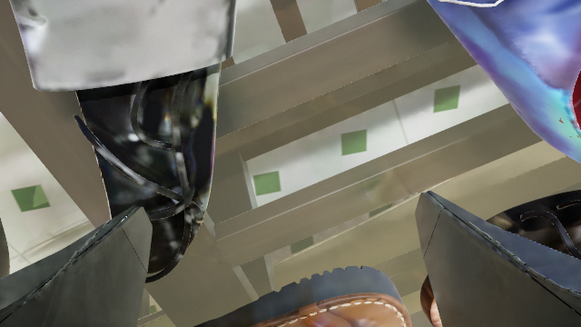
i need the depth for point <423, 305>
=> 28.6 cm
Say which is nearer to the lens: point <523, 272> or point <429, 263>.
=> point <523, 272>
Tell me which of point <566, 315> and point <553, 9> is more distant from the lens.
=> point <553, 9>
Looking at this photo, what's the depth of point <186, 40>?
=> 18.5 cm
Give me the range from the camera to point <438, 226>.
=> 13.1 cm
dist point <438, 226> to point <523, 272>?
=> 4.4 cm
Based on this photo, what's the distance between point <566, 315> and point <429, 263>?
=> 6.6 cm
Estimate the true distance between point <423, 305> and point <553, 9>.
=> 17.1 cm
